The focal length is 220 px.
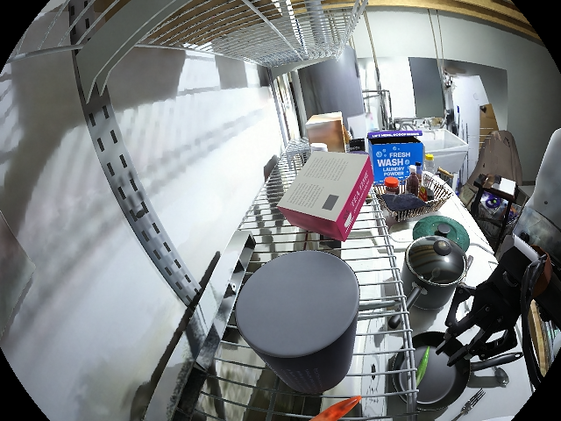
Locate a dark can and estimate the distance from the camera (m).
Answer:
(279,301), 0.129 m

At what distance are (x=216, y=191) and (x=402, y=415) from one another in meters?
0.463

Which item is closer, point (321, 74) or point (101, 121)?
point (101, 121)

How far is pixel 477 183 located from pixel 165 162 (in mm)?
2048

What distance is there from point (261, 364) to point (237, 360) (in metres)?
0.175

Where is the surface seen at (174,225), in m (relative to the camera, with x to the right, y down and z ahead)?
(-0.162, 0.023, 0.302)

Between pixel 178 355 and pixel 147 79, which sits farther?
pixel 147 79

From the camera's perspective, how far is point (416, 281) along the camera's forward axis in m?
0.444

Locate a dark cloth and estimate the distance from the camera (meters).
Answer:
(394, 205), 0.731 meters

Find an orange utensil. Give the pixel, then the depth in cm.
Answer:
[335,409], 13.5 cm

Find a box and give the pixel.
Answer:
(328, 189)

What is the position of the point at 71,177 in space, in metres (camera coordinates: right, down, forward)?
(-0.212, -0.033, 0.142)

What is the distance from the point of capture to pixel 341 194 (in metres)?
0.330

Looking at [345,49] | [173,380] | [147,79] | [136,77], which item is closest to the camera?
[173,380]

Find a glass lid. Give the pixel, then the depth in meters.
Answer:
[427,255], 0.455 meters

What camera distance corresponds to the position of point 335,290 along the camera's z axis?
4.80 inches

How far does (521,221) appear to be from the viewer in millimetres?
134

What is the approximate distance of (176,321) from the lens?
27.2cm

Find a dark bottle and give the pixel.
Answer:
[409, 182]

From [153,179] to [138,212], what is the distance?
61mm

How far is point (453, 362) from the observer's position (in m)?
0.174

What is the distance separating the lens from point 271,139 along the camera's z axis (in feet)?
2.706

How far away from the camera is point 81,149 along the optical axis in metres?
0.152
